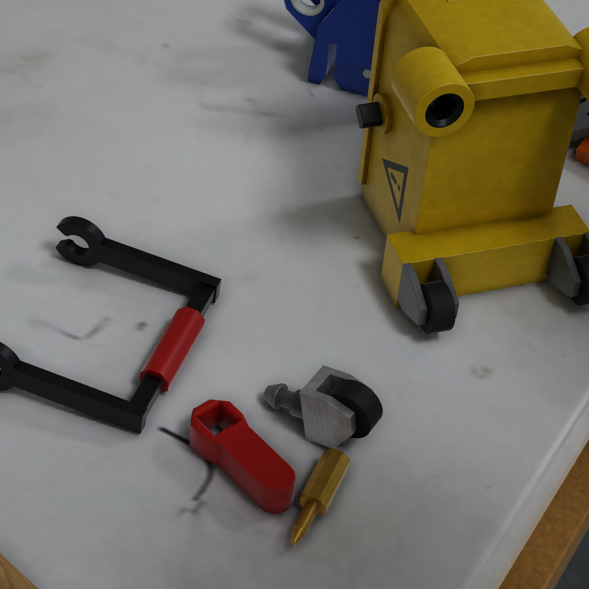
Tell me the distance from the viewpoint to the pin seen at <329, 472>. 0.570 m
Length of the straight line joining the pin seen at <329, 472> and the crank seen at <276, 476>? 0.023 m
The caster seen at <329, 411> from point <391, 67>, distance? 0.178 m
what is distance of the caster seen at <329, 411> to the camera 0.577 m
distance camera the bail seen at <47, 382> 0.591 m
